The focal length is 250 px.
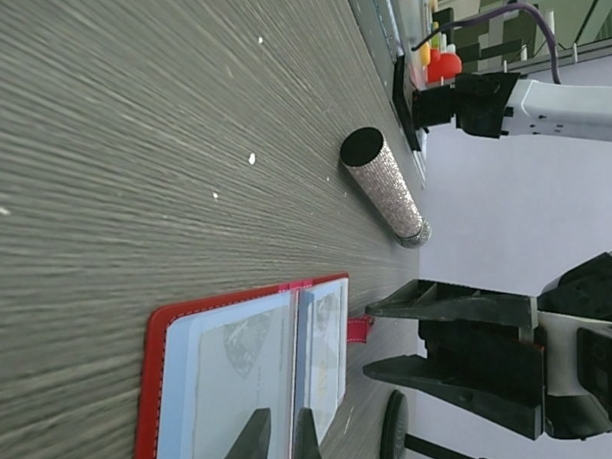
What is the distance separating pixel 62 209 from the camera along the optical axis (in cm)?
7.1

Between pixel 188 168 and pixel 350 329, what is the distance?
0.623 ft

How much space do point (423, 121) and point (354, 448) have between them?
1.502 ft

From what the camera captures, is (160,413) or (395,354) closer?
(160,413)

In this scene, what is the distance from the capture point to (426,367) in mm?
217

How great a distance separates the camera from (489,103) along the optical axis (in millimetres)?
336

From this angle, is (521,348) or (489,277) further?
(489,277)

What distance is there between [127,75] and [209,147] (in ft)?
0.105

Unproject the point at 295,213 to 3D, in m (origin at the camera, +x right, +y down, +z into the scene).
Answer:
(-0.005, -0.010, 0.158)

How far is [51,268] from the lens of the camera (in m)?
0.069

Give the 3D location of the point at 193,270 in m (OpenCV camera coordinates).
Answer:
(-0.042, 0.015, 0.101)

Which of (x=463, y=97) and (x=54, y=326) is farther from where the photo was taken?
(x=463, y=97)

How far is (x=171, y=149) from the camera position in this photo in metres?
0.093

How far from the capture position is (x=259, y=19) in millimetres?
129

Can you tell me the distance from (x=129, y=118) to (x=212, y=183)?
0.033 m

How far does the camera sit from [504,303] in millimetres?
181

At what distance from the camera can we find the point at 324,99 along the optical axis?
0.188 m
